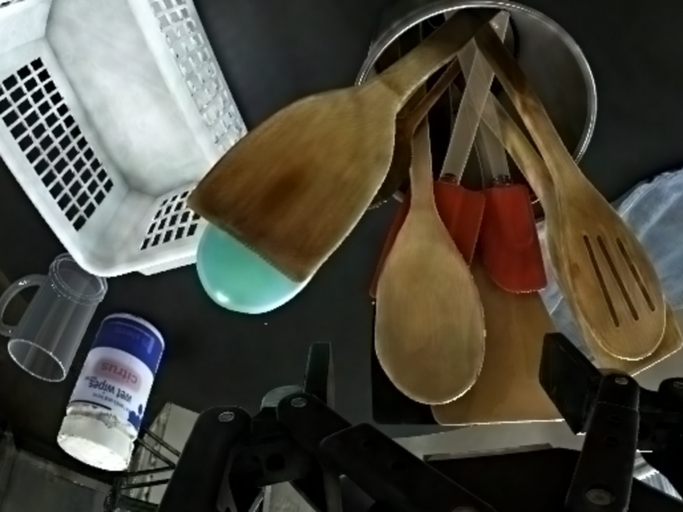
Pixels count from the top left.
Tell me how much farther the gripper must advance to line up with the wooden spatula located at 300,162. 0.036 m
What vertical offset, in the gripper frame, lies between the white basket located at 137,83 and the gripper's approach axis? Up by 0.152 m
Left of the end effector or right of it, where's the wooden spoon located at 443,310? Right
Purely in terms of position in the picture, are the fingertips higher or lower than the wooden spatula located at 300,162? Lower
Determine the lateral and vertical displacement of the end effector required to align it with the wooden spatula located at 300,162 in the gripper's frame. Left by 0.051 m, up by 0.069 m
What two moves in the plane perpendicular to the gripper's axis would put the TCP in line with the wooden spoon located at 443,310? Right by 0.017 m, down by 0.012 m
